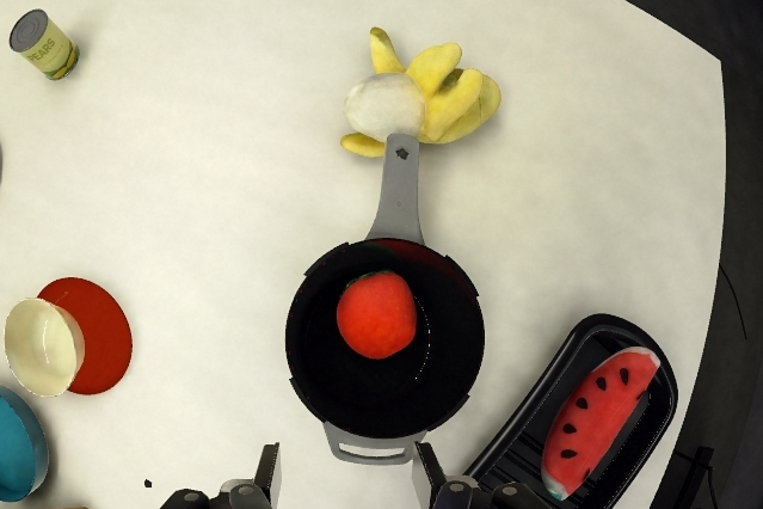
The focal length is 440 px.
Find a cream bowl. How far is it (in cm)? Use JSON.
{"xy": [50, 369], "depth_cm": 29.8}
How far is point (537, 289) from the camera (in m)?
0.32
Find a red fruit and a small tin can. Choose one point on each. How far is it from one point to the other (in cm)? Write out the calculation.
Red fruit: pixel (386, 312), depth ~ 26.0 cm
Small tin can: pixel (57, 60), depth ~ 32.2 cm
Offset across the image ~ 34.4 cm
Depth offset = 32.2 - 26.0 = 6.2 cm
Straight-line distance = sqrt(offset across the image**2 + depth offset**2) = sqrt(34.4**2 + 6.2**2) = 35.0 cm
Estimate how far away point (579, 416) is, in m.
0.27
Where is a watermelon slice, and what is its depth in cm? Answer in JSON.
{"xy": [570, 430], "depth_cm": 26.4}
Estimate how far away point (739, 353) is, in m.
1.03
